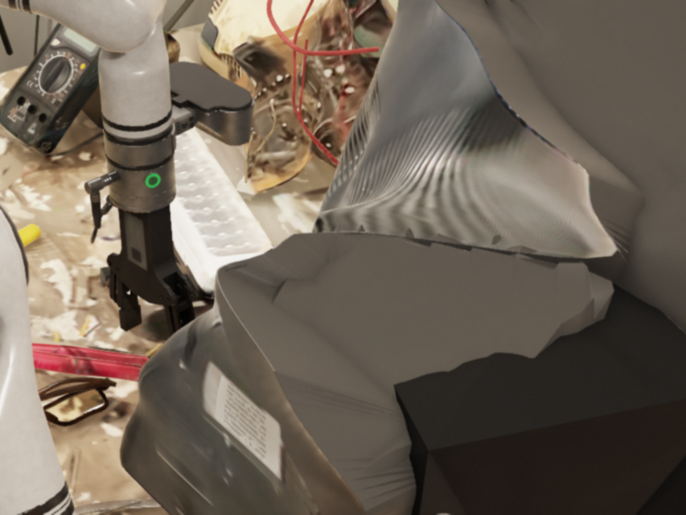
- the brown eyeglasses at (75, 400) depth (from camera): 6.8 feet
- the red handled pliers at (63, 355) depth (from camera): 6.8 feet
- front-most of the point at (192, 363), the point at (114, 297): the point at (192, 363)
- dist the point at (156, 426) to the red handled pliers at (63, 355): 1.2 feet
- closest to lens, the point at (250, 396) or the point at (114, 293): the point at (250, 396)
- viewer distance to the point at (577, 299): 5.3 feet
